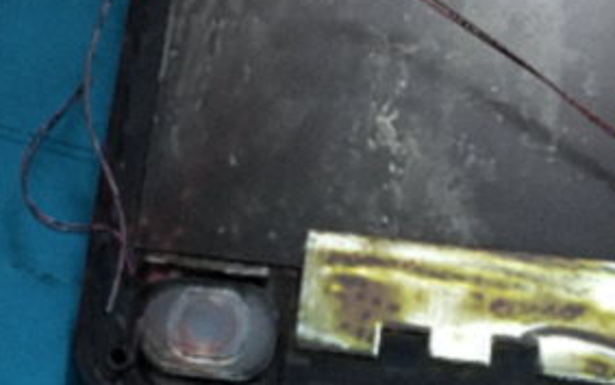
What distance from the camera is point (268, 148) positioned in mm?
177

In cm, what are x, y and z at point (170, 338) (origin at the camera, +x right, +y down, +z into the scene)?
(-2.2, 2.3, 16.7)

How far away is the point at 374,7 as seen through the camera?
0.184 m

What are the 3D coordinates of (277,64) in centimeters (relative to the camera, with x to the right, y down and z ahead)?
(-0.5, -2.1, 18.1)

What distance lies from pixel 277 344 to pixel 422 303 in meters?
0.024

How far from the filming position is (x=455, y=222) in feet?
0.573

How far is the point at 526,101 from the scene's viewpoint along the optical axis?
18.0 cm

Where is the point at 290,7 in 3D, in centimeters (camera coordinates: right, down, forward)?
(-0.3, -3.1, 18.4)

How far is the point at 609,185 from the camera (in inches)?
6.95

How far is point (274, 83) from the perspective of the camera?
7.11 inches

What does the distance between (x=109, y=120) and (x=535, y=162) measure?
2.79 inches

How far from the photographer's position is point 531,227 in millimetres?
175

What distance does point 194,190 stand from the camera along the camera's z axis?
175 millimetres

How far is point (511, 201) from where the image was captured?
176 millimetres
